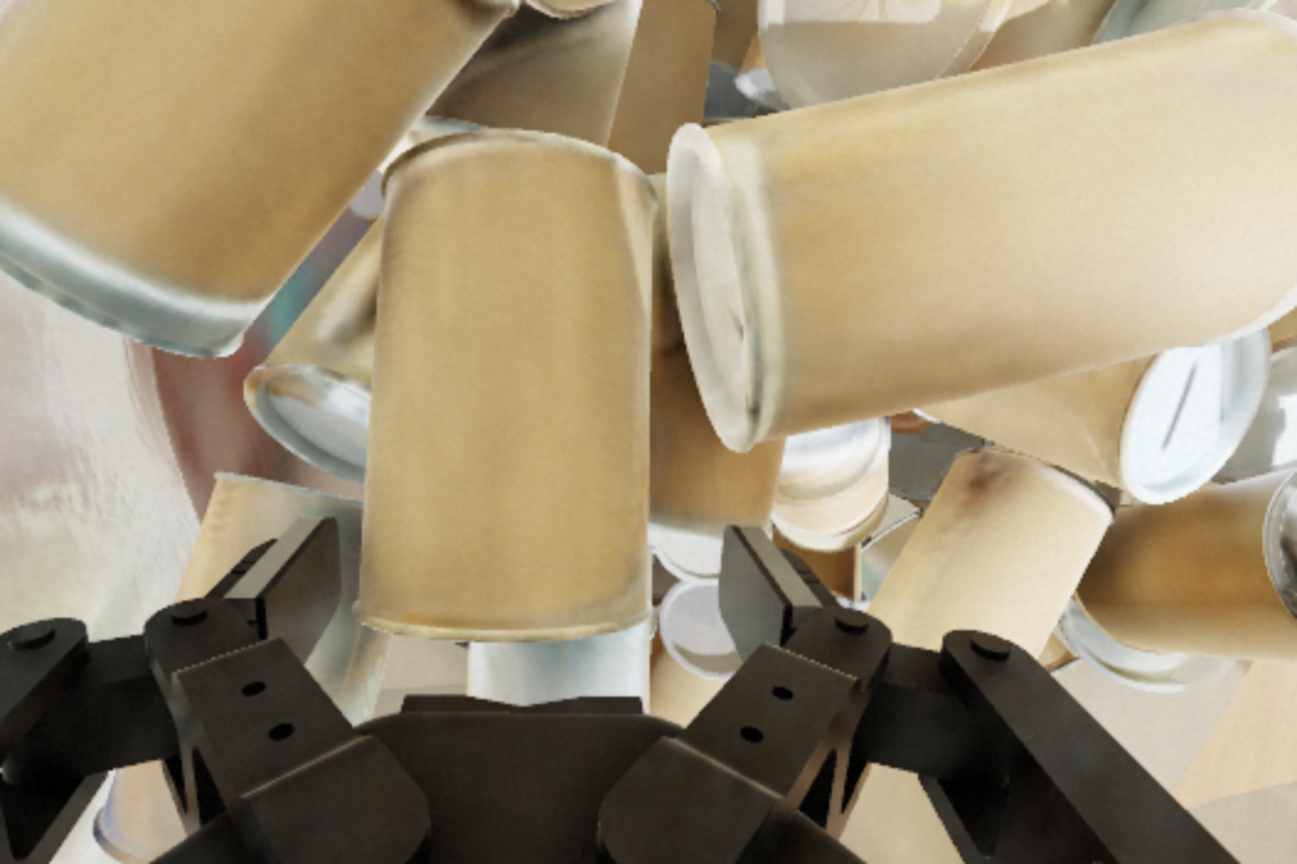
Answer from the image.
* **depth to the coin tube at (547, 311):** 12.5 centimeters.
* **the coin tube at (547, 311) long side:** 9.7 centimeters.
* **the coin tube at (547, 311) width:** 5.8 centimeters.
